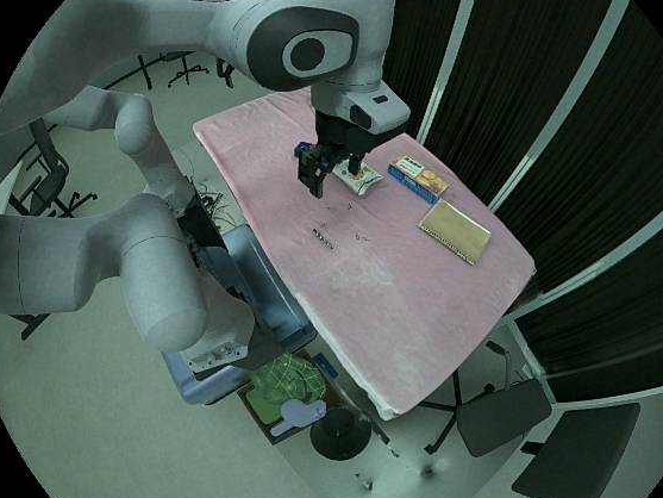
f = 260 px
**Question:** Verify: the green checked cloth at column 296, row 381 has smaller depth from the camera than the black round container at column 337, row 427.
**Answer:** yes

**Question:** Which sits in front relative to the camera, the spot at pixel column 202, row 311 or the brown spiral notebook at column 439, row 223?
**Answer:** the spot at pixel column 202, row 311

**Question:** Tell me the distance from the camera to the blue orange biscuit box at column 426, row 190. Measure in m. No need to be exact.
**Answer:** 0.81 meters

**Question:** Find the distance between the spot at pixel column 344, row 94 and the camera. Measure in m. No need to be exact.
**Answer:** 0.26 meters

